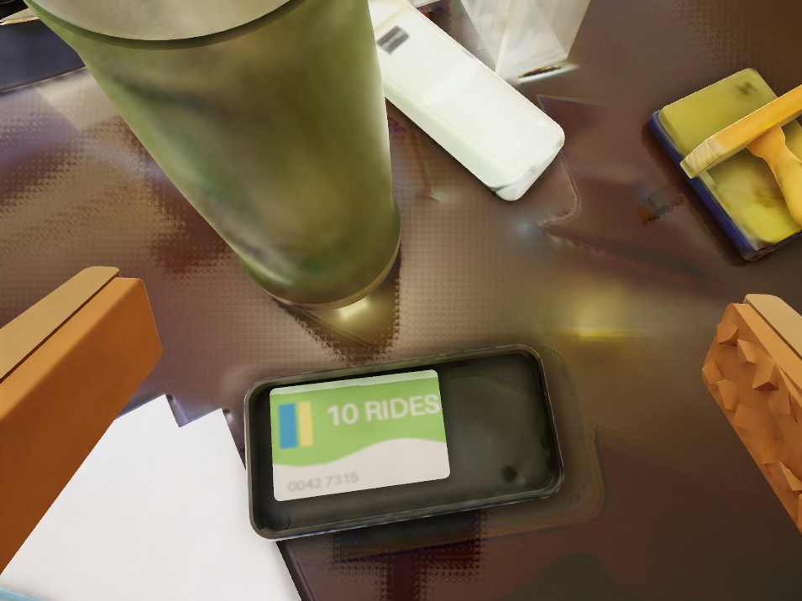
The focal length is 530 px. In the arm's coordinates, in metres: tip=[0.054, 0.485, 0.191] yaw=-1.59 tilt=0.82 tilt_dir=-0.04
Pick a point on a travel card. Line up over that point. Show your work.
Travel card: at (331, 440)
Going straight down, the gripper lands at: (416, 411)
Offset right in the picture ≈ -0.041 m
Offset up in the picture ≈ -0.015 m
Picture right, in the arm's axes = (cos(yaw), sin(yaw)) = (cos(-1.59), sin(-1.59)) = (-0.019, -1.000)
Picture up, in the arm's axes = (-sin(yaw), cos(yaw)) = (1.000, -0.019)
Move = offset right × picture right + offset up × picture up = -0.041 × (-0.019, -1.000) + (-0.015) × (1.000, -0.019) = (-0.014, 0.041) m
Target = tip + move = (0.054, 0.485) + (-0.014, 0.041) = (0.040, 0.526) m
Length of the move = √((-0.014)² + 0.041²) = 0.043 m
Already lined up (within 0.02 m)? 0.043 ≥ 0.02, so no
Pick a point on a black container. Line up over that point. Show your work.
Black container: at (495, 399)
Going straight down, the gripper lands at: (416, 411)
Offset right in the picture ≈ 0.040 m
Offset up in the picture ≈ 0.008 m
Picture right, in the arm's axes = (cos(yaw), sin(yaw)) = (cos(-1.59), sin(-1.59)) = (-0.019, -1.000)
Picture up, in the arm's axes = (-sin(yaw), cos(yaw)) = (1.000, -0.019)
Move = offset right × picture right + offset up × picture up = 0.040 × (-0.019, -1.000) + 0.008 × (1.000, -0.019) = (0.007, -0.040) m
Target = tip + move = (0.054, 0.485) + (0.007, -0.040) = (0.061, 0.445) m
Length of the move = √(0.007² + (-0.040)²) = 0.041 m
Already lined up (within 0.02 m)? 0.041 ≥ 0.02, so no
